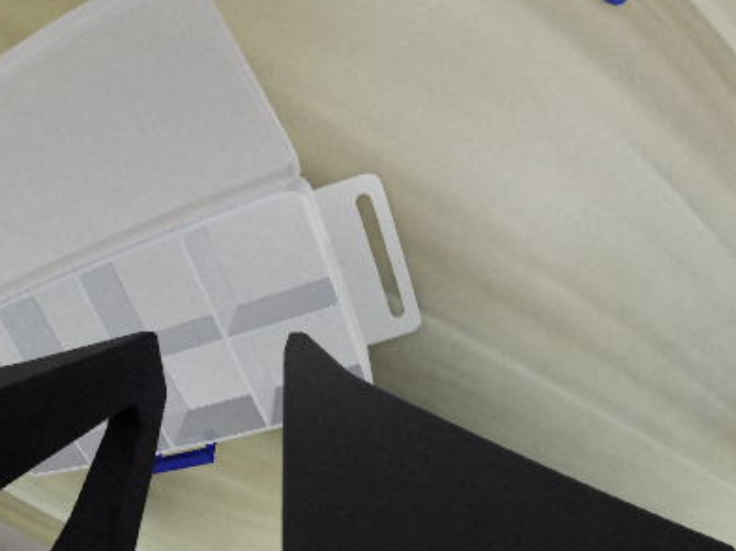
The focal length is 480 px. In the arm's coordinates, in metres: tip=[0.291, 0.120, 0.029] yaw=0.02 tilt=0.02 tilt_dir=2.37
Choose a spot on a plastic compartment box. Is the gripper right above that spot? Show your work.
Plastic compartment box: pixel (128, 148)
Where the gripper would land: (259, 259)
Gap right in the image ≈ -0.018 m
Gap up in the image ≈ 0.038 m
Image right, in the arm's axes = (cos(yaw), sin(yaw)) = (cos(0.02), sin(0.02)) = (1.000, 0.020)
Image up, in the arm's axes = (-sin(yaw), cos(yaw)) = (-0.020, 1.000)
Move = gap right × image right + gap up × image up = -0.018 × (1.000, 0.020) + 0.038 × (-0.020, 1.000) = (-0.019, 0.038) m
New position = tip + move = (0.291, 0.120) + (-0.019, 0.038) = (0.272, 0.158) m
Length of the move = √((-0.019)² + 0.038²) = 0.042 m
Lined up (within 0.02 m)? 0.042 ≥ 0.02, so no
